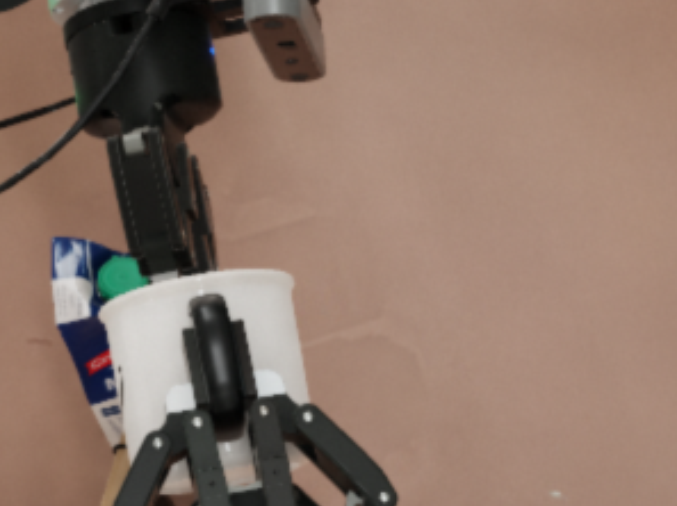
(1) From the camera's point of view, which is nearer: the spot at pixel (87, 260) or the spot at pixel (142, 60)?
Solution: The spot at pixel (142, 60)
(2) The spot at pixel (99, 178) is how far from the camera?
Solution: Approximately 1.56 m
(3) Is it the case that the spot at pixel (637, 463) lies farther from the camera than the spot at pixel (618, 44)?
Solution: No
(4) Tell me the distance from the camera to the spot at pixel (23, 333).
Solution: Approximately 1.49 m
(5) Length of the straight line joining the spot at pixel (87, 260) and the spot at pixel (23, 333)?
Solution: Approximately 0.25 m
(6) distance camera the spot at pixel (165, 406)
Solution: Approximately 0.88 m
